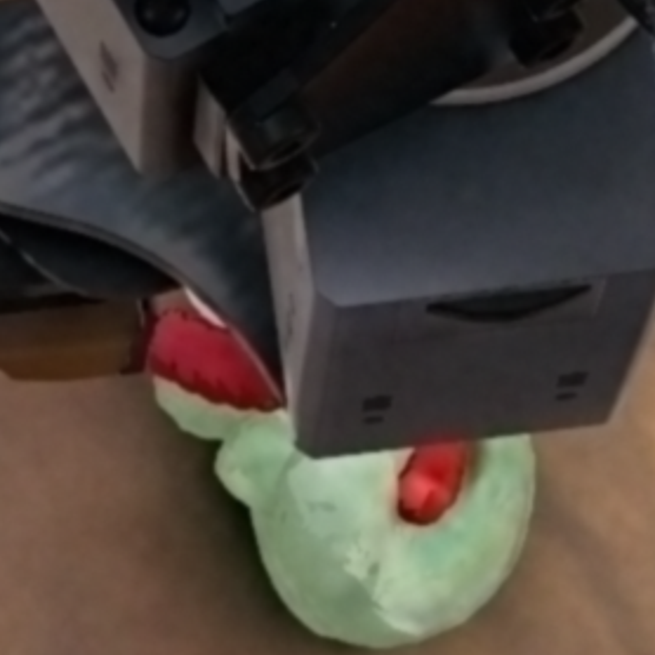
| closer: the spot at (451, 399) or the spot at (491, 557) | The spot at (451, 399) |
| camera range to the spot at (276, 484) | 51.0 centimetres |
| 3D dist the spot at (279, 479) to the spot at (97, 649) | 4.0 centimetres |
